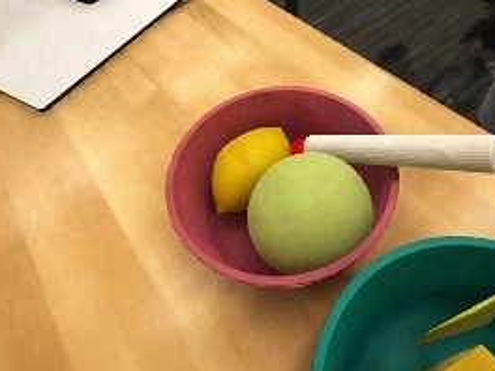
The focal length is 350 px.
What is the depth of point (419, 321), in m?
0.165
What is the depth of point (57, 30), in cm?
36.5
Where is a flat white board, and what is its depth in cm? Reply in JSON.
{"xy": [38, 68], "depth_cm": 32.8}
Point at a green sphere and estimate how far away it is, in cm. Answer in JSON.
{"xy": [295, 208], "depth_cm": 15.1}
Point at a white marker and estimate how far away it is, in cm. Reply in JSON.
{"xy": [355, 152], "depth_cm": 17.9}
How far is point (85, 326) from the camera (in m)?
0.191
